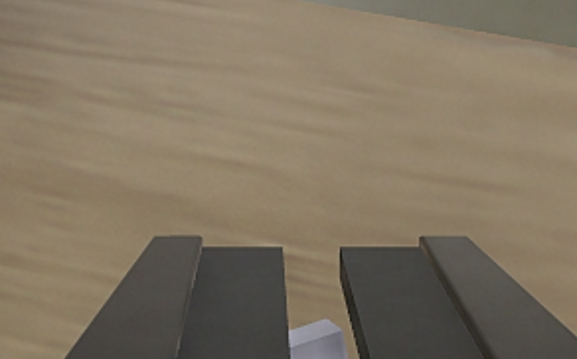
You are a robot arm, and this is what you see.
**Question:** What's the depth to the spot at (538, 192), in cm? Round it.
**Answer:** 15 cm

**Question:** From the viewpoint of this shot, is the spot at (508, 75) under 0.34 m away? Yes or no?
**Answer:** yes

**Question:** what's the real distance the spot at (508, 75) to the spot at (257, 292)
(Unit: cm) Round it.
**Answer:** 8 cm

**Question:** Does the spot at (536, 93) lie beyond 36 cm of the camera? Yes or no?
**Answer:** no

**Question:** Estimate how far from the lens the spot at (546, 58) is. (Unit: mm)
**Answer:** 144 mm

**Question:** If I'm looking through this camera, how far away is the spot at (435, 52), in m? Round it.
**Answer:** 0.15 m

